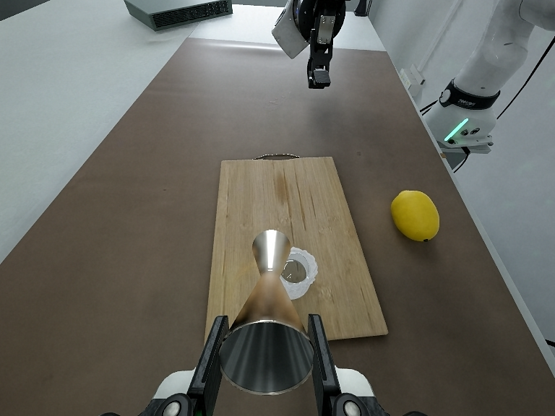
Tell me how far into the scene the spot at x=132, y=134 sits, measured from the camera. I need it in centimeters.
47.5cm
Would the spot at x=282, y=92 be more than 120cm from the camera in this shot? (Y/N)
N
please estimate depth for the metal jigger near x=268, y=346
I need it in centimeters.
11.8cm
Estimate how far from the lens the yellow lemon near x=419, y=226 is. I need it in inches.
12.1in
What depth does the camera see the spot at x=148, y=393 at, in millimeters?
233mm
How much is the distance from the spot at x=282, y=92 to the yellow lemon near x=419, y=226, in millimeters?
515mm
